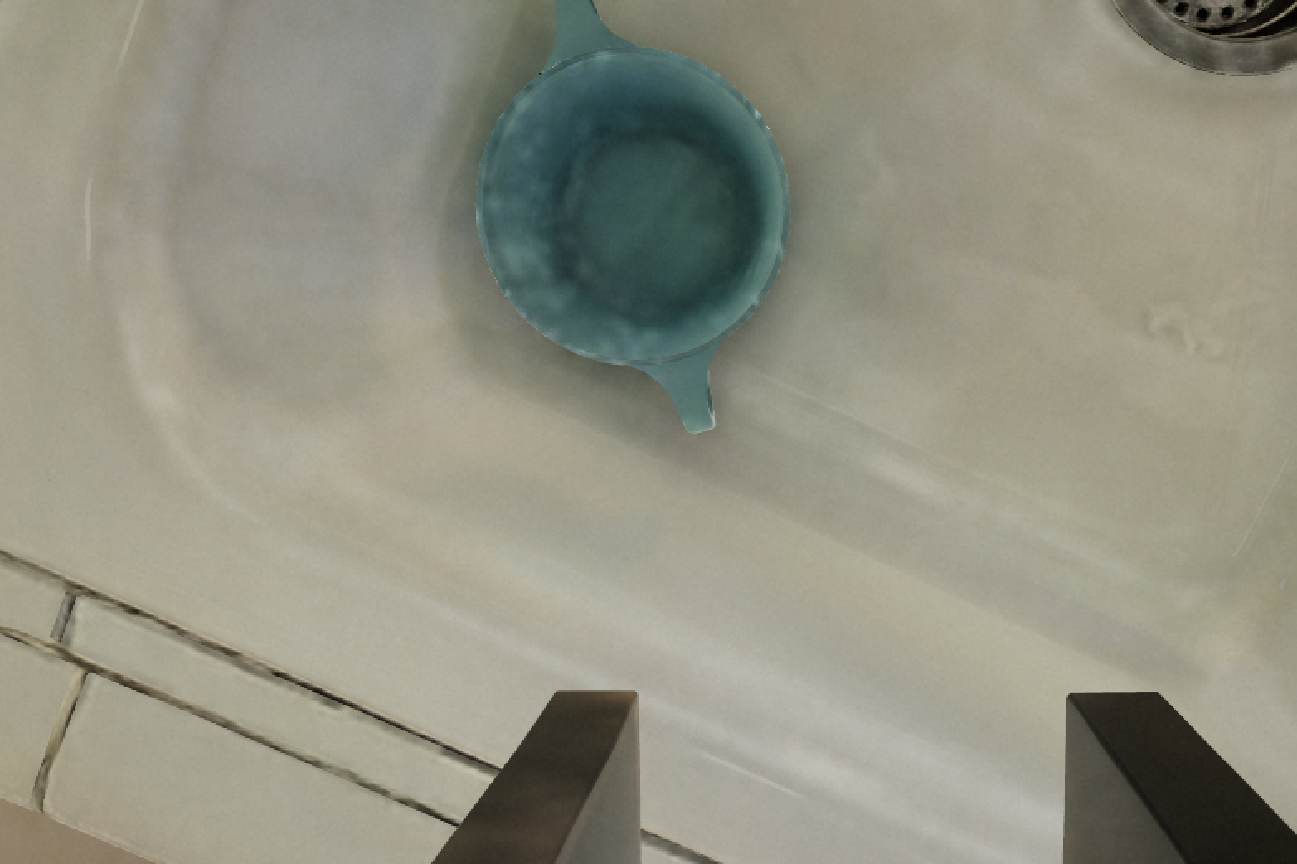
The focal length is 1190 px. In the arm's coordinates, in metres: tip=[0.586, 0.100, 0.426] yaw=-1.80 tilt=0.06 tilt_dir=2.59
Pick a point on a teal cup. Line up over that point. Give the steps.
Teal cup: pixel (662, 251)
Going straight down, the gripper lands at: (831, 376)
Gap right in the image ≈ -0.061 m
Gap up in the image ≈ 0.046 m
Image right, in the arm's axes = (cos(yaw), sin(yaw)) = (cos(-1.80), sin(-1.80)) = (-0.227, -0.974)
Image up, in the arm's axes = (-sin(yaw), cos(yaw)) = (0.974, -0.227)
Move = gap right * image right + gap up * image up = -0.061 * (-0.227, -0.974) + 0.046 * (0.974, -0.227) = (0.059, 0.049) m
Goal = tip + move = (0.586, 0.100) + (0.059, 0.049) = (0.645, 0.149) m
Distance to move = sqrt(0.059^2 + 0.049^2) = 0.077 m
Lined up already (within 0.02 m)? 0.077 >= 0.02, so no
